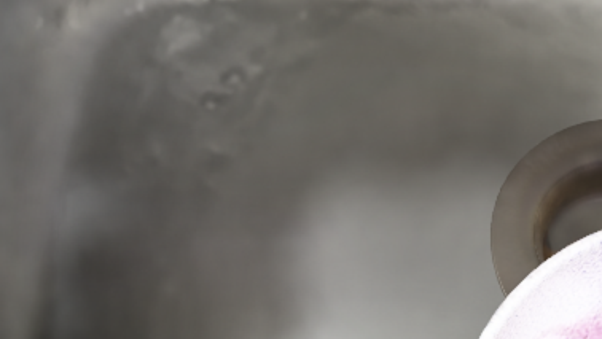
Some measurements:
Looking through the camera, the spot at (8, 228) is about 12.1in away.
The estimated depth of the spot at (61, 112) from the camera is 12.8in.
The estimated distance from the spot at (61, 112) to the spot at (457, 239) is 5.8in.
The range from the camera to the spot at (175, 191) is 12.2in.
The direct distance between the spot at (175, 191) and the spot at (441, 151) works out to 3.6in.
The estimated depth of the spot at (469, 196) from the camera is 11.6in.
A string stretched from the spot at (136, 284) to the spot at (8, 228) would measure 1.9in.
